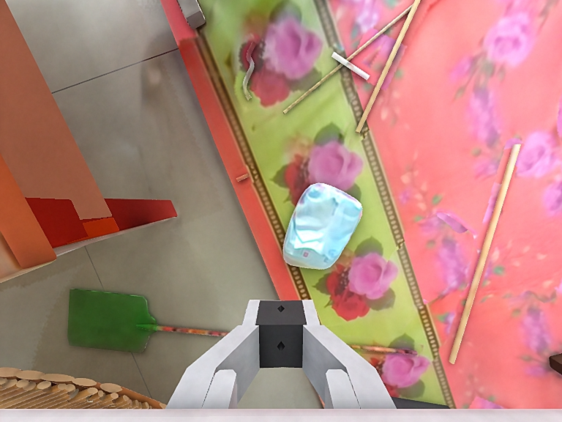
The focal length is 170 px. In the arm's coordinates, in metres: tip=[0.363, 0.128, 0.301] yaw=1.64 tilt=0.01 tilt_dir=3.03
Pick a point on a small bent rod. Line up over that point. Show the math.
Small bent rod: pixel (249, 52)
Going straight down, the gripper lands at: (280, 220)
Offset right in the image ≈ -0.056 m
Offset up in the image ≈ 0.301 m
Image right, in the arm's axes = (cos(yaw), sin(yaw)) = (cos(1.64), sin(1.64)) = (-0.069, 0.998)
Image up, in the arm's axes = (-sin(yaw), cos(yaw)) = (-0.998, -0.069)
Move = offset right × image right + offset up × image up = -0.056 × (-0.069, 0.998) + 0.301 × (-0.998, -0.069) = (-0.297, -0.077) m
Goal = tip + move = (0.363, 0.128) + (-0.297, -0.077) = (0.066, 0.051) m
Length of the move = √((-0.297)² + (-0.077)²) = 0.307 m
Lined up to begin with (within 0.02 m)? 0.307 ≥ 0.02, so no
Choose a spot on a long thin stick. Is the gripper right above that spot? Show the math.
Long thin stick: pixel (385, 69)
Going straight down, the gripper lands at: (280, 220)
Offset right in the image ≈ 0.184 m
Offset up in the image ≈ 0.271 m
Image right, in the arm's axes = (cos(yaw), sin(yaw)) = (cos(1.64), sin(1.64)) = (-0.069, 0.998)
Image up, in the arm's axes = (-sin(yaw), cos(yaw)) = (-0.998, -0.069)
Move = offset right × image right + offset up × image up = 0.184 × (-0.069, 0.998) + 0.271 × (-0.998, -0.069) = (-0.283, 0.165) m
Goal = tip + move = (0.363, 0.128) + (-0.283, 0.165) = (0.080, 0.293) m
Length of the move = √((-0.283)² + 0.165²) = 0.328 m
Lined up (within 0.02 m)? 0.328 ≥ 0.02, so no
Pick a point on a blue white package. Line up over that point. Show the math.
Blue white package: pixel (328, 217)
Going straight down, the gripper lands at: (280, 220)
Offset right in the image ≈ 0.083 m
Offset up in the image ≈ 0.010 m
Image right, in the arm's axes = (cos(yaw), sin(yaw)) = (cos(1.64), sin(1.64)) = (-0.069, 0.998)
Image up, in the arm's axes = (-sin(yaw), cos(yaw)) = (-0.998, -0.069)
Move = offset right × image right + offset up × image up = 0.083 × (-0.069, 0.998) + 0.010 × (-0.998, -0.069) = (-0.016, 0.082) m
Goal = tip + move = (0.363, 0.128) + (-0.016, 0.082) = (0.347, 0.210) m
Length of the move = √((-0.016)² + 0.082²) = 0.084 m
Lined up to begin with (within 0.02 m)? 0.084 ≥ 0.02, so no
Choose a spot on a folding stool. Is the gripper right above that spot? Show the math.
Folding stool: pixel (192, 10)
Going straight down, the gripper lands at: (280, 220)
Offset right in the image ≈ -0.145 m
Offset up in the image ≈ 0.350 m
Image right, in the arm's axes = (cos(yaw), sin(yaw)) = (cos(1.64), sin(1.64)) = (-0.069, 0.998)
Image up, in the arm's axes = (-sin(yaw), cos(yaw)) = (-0.998, -0.069)
Move = offset right × image right + offset up × image up = -0.145 × (-0.069, 0.998) + 0.350 × (-0.998, -0.069) = (-0.339, -0.169) m
Goal = tip + move = (0.363, 0.128) + (-0.339, -0.169) = (0.024, -0.041) m
Length of the move = √((-0.339)² + (-0.169)²) = 0.379 m
Lined up (within 0.02 m)? 0.379 ≥ 0.02, so no
